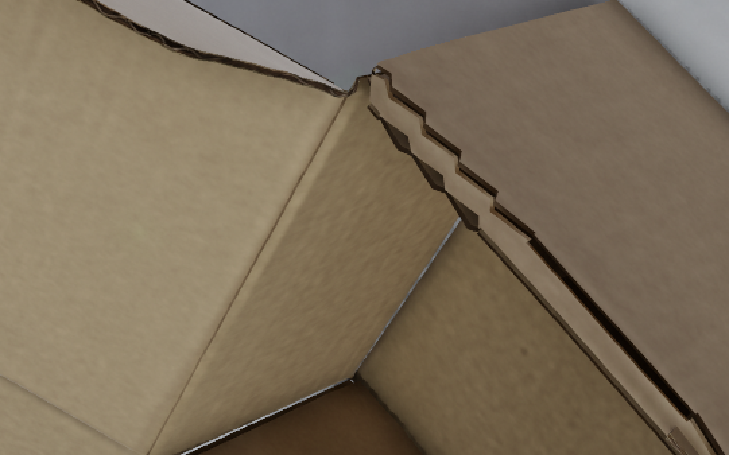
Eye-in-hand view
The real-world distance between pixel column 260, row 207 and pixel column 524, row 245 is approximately 5.2 cm.
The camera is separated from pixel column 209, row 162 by 23.4 cm.
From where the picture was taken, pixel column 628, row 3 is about 25.2 cm away.
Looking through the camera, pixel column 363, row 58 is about 29.9 cm away.
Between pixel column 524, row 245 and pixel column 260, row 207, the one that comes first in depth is pixel column 524, row 245.
